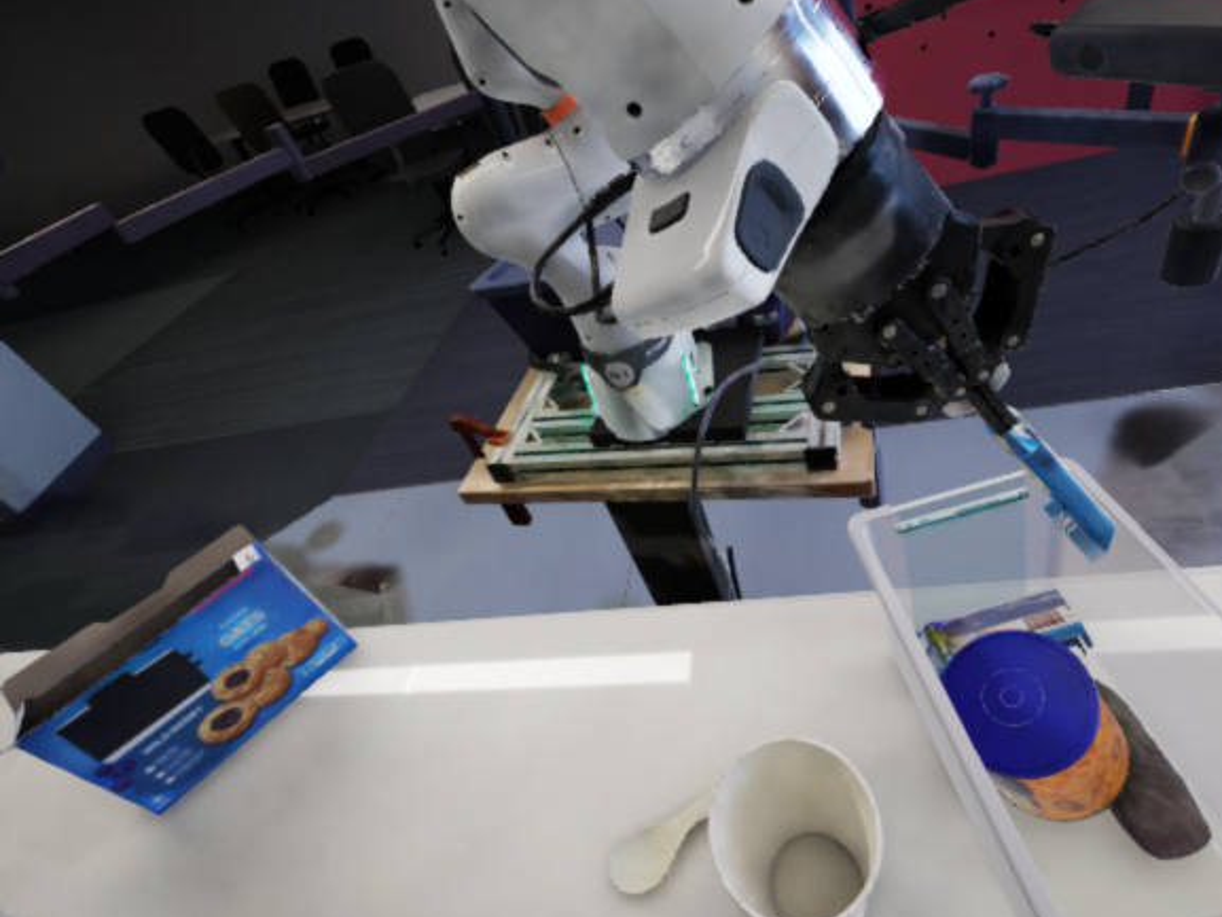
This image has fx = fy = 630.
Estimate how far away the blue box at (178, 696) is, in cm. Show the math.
Actual size ~ 15.8 cm
Edge pixels: (113, 620), (229, 756)
Apparent size = sqrt((229 - 113)**2 + (756 - 620)**2) = 179 px
Depth = focal length * actual size / apparent size = 630 * 15.8 / 179 = 55.6 cm
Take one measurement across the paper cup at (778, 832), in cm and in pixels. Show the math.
Actual size ~ 8.9 cm
Edge pixels: (707, 832), (883, 832)
Apparent size = 883 - 707 = 176 px
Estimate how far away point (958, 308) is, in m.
0.270
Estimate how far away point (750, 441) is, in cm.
83.7
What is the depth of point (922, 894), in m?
0.381
